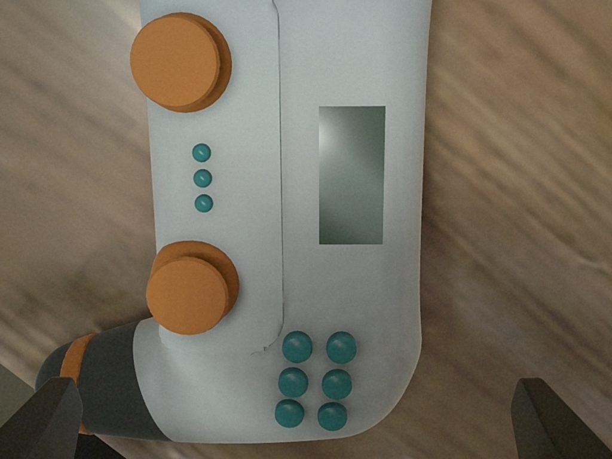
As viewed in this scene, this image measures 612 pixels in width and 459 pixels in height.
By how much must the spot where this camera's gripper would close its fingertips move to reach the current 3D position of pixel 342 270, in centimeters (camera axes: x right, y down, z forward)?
(1.0, -2.3, 1.7)

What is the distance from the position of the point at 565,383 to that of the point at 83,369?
0.14 metres

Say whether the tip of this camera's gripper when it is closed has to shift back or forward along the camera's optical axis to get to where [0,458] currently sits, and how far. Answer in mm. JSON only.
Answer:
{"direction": "back", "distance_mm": 23}

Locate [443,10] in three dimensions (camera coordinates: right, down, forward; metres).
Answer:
(0.038, -0.060, 0.176)

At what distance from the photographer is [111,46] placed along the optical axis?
180 millimetres

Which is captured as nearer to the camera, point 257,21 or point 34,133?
point 257,21

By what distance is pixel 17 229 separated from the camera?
0.19 meters

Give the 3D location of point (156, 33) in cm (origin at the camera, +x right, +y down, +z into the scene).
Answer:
(-2.8, -3.7, 12.2)

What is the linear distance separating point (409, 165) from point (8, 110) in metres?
0.12

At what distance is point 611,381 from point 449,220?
73 millimetres

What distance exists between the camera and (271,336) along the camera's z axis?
146 mm

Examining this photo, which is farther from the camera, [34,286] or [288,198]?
[34,286]

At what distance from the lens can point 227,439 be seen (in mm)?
163

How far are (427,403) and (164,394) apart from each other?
8.7 centimetres

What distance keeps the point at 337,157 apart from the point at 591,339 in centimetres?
11.3

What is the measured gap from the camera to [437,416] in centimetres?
20.4

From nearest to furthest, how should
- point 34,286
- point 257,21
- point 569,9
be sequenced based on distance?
point 257,21
point 569,9
point 34,286

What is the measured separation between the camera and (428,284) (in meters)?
0.19

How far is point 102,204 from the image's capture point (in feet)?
0.62

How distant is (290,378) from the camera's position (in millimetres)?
145

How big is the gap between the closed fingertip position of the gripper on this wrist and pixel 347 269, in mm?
31

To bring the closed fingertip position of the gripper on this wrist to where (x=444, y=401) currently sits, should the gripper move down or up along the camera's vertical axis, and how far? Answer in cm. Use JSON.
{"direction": "down", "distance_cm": 2.2}

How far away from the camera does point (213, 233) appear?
141 mm

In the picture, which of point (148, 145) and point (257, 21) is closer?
point (257, 21)

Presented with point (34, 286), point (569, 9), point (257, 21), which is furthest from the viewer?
point (34, 286)

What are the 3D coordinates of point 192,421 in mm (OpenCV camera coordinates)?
(-28, 48, 160)

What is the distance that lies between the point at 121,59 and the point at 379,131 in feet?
0.28
